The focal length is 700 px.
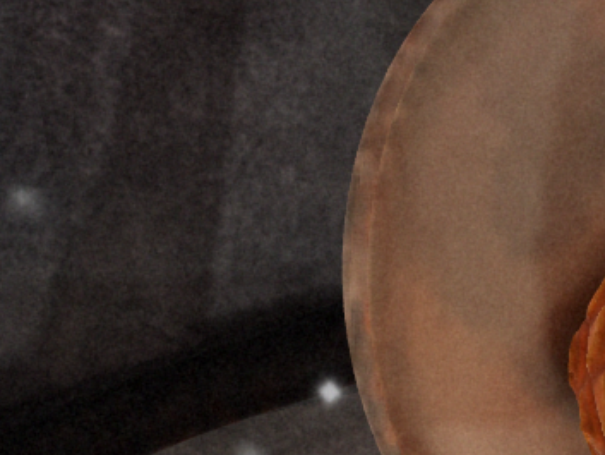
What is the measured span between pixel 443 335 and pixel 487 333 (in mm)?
13

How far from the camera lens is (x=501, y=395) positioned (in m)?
0.175

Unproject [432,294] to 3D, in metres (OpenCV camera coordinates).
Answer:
(0.032, 0.016, 0.169)

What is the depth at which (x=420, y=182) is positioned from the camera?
168 mm

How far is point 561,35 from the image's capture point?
0.589 feet

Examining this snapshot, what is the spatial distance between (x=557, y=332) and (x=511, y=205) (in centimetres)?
3.6

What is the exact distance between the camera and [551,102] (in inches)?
7.04

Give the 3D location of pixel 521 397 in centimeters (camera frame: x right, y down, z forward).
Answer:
(5.7, 4.4, 17.7)

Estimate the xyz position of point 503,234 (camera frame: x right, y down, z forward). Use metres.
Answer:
(0.051, 0.002, 0.175)

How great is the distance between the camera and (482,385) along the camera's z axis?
0.173m

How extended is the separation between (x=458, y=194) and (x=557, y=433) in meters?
0.069

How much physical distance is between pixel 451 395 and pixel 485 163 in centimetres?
5.8

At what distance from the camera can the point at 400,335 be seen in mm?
166

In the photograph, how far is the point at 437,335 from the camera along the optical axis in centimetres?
16.9

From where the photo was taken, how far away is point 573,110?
181 mm

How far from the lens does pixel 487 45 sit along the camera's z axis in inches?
6.81

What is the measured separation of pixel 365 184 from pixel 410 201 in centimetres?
2.7
